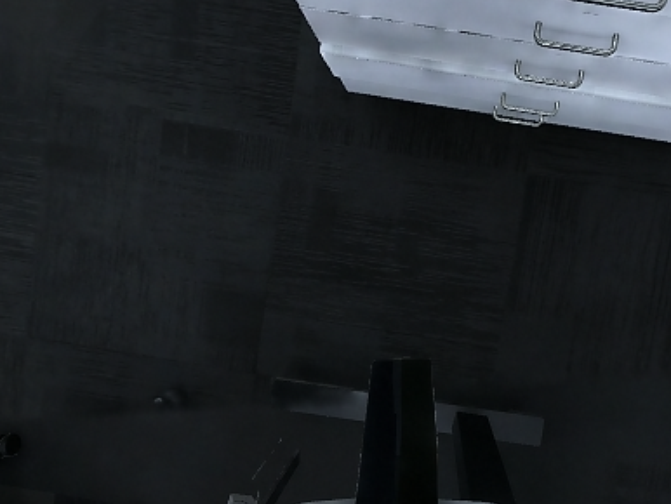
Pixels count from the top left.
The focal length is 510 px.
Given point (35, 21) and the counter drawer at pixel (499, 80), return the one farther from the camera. Point (35, 21).
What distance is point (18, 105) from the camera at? 1440 millimetres.
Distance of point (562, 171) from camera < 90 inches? Yes.
